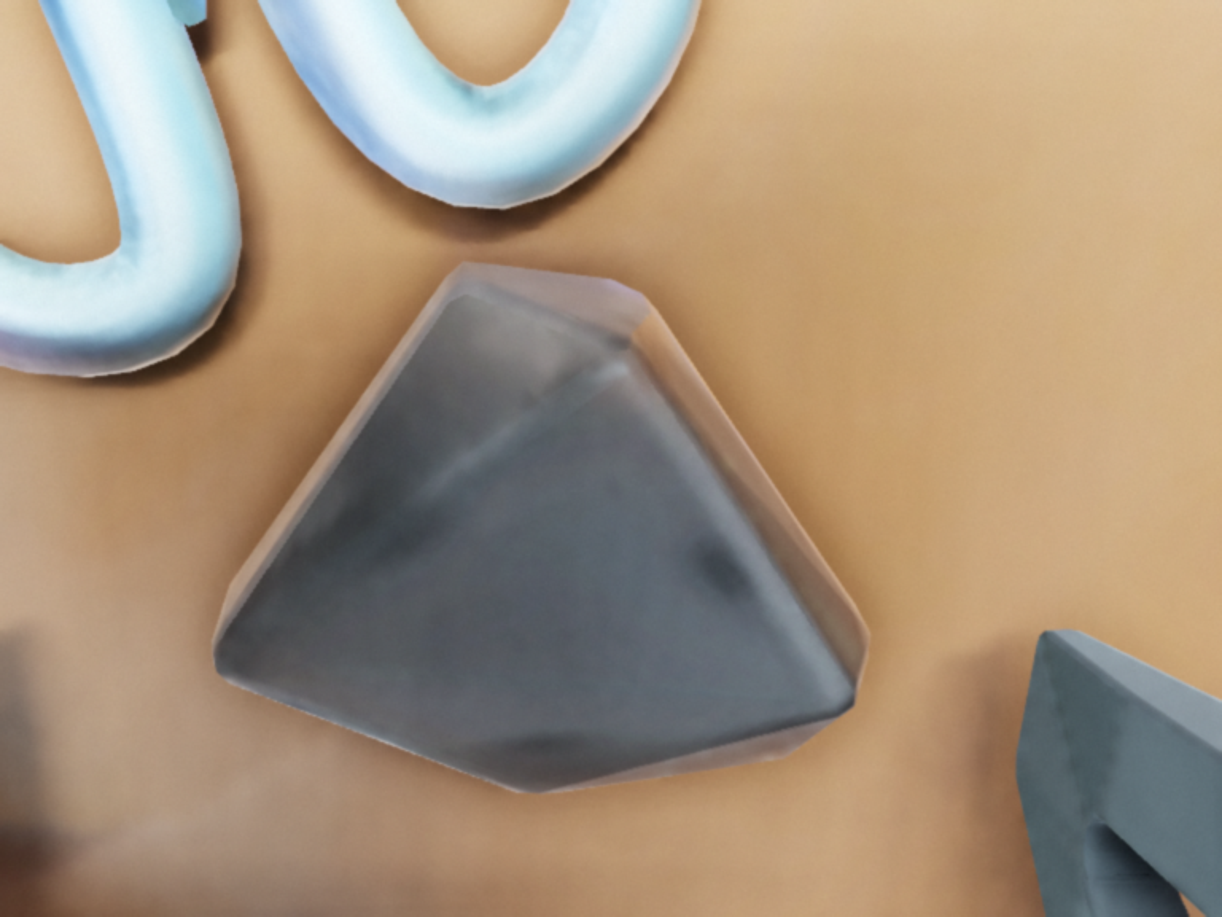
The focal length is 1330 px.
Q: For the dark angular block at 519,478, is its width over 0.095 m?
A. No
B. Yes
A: A
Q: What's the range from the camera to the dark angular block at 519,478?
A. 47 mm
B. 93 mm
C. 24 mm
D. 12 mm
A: B
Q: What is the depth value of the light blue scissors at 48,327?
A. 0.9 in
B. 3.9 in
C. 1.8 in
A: B
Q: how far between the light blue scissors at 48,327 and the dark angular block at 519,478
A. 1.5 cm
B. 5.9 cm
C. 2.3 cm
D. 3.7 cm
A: D
